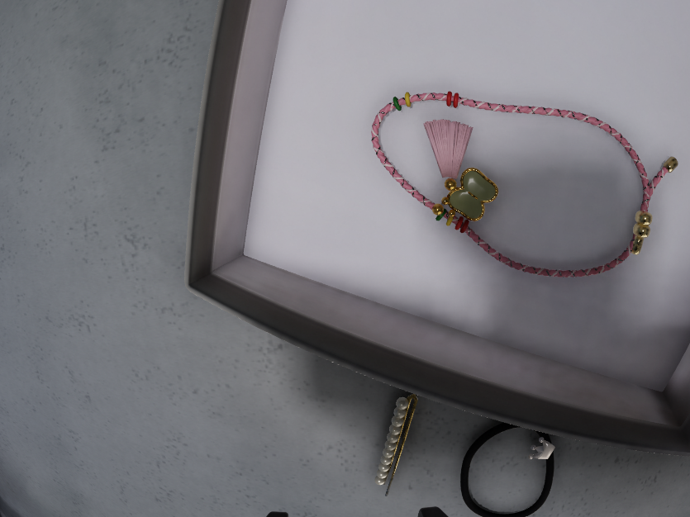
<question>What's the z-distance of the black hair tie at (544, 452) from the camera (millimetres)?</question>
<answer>158mm</answer>
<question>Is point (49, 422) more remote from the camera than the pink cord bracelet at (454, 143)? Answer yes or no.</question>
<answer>Yes</answer>
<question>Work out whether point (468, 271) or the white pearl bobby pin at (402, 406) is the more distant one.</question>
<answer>The white pearl bobby pin at (402, 406)</answer>
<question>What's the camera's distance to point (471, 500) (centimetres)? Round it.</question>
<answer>18cm</answer>
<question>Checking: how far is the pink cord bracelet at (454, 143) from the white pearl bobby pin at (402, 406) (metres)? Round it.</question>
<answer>0.11m</answer>
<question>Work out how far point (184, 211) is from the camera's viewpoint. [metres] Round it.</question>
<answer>0.19m</answer>
